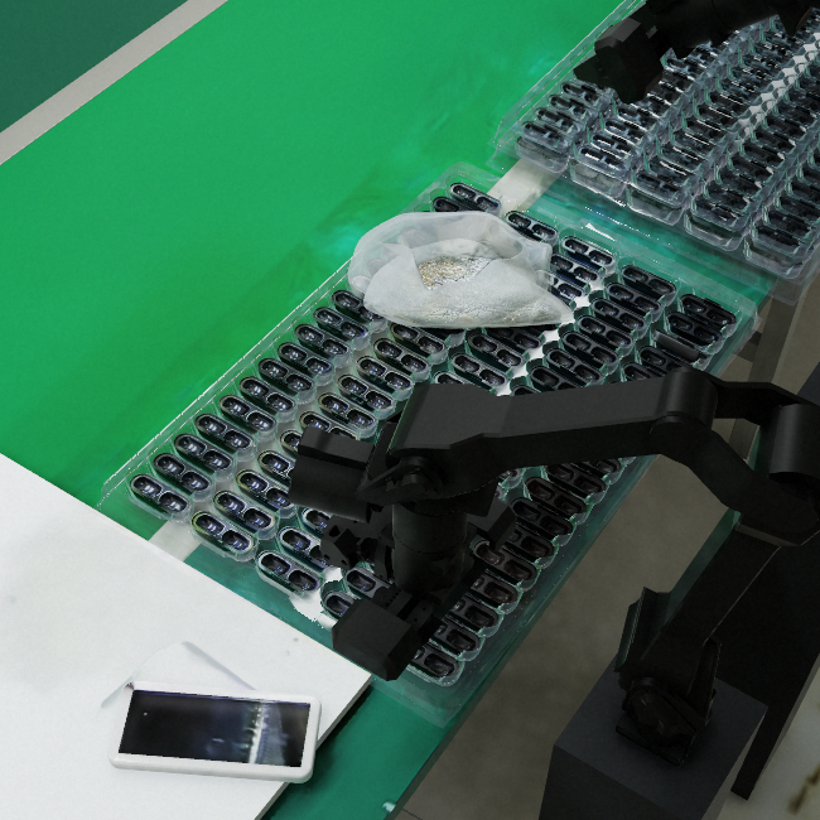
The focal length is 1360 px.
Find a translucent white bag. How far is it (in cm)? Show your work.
Location: (501, 268)
Endpoints: (348, 272), (549, 267)
Span in pixels = √((549 − 348)² + (272 − 267)²) = 201 px
Real span ≈ 20.9 cm
Depth = focal length × real span ÷ span in pixels = 1360 × 20.9 ÷ 201 = 141.4 cm
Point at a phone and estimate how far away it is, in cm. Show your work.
Location: (139, 737)
Endpoints: (114, 724), (317, 740)
Span in pixels = √((317 − 114)² + (740 − 724)²) = 204 px
Real span ≈ 16.8 cm
Depth = focal length × real span ÷ span in pixels = 1360 × 16.8 ÷ 204 = 112.0 cm
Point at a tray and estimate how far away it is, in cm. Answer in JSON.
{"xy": [674, 217], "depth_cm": 151.2}
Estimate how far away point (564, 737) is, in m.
1.179
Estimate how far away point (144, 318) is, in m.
1.423
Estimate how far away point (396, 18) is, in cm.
175.4
